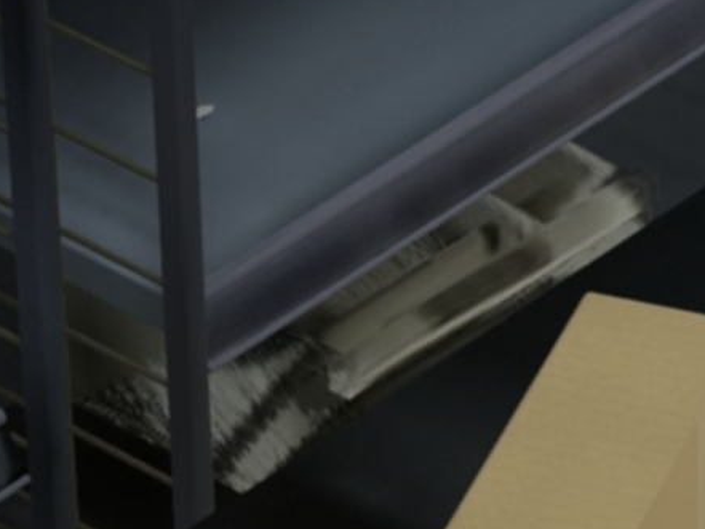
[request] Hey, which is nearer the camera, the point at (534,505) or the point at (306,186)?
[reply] point at (534,505)
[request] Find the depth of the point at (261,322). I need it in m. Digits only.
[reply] 2.82
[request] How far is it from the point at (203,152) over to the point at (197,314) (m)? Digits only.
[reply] 0.15
